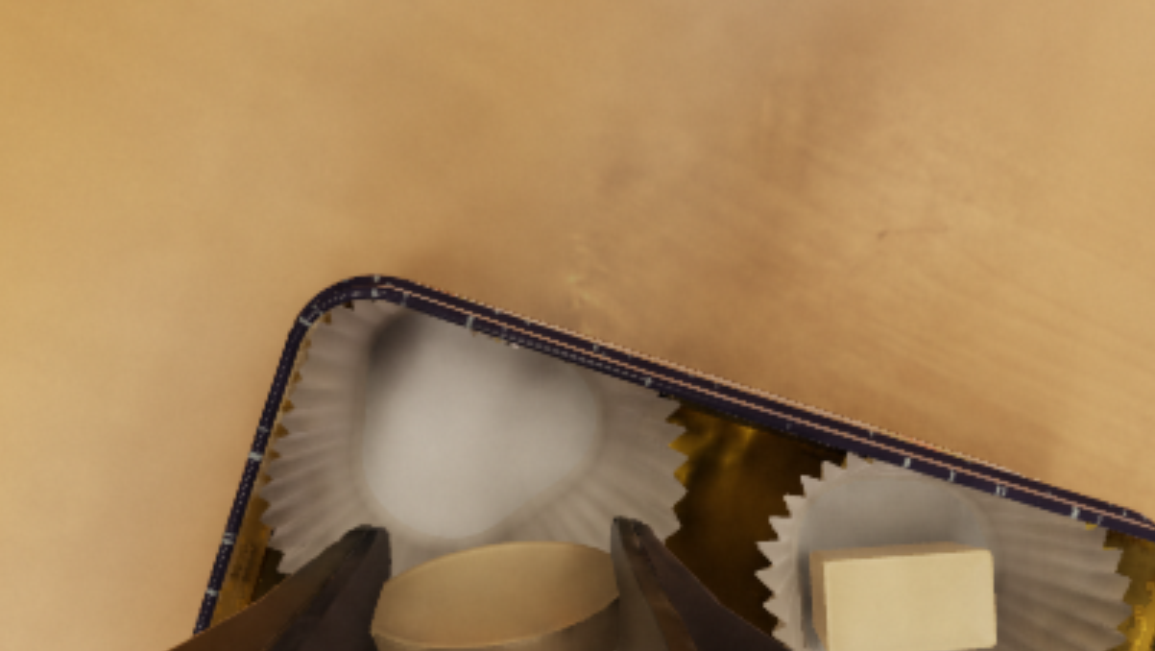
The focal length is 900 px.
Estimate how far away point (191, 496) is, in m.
0.200
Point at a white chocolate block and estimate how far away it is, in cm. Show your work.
Location: (871, 603)
Opposite edges: (812, 605), (993, 593)
Size in pixels = sqrt((993 - 812)**2 + (605 - 593)**2) = 181 px
True size ~ 3.8 cm
Distance = focal length * true size / size in pixels = 900 * 3.8 / 181 = 18.9 cm
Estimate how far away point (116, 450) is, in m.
0.199
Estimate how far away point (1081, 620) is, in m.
0.185
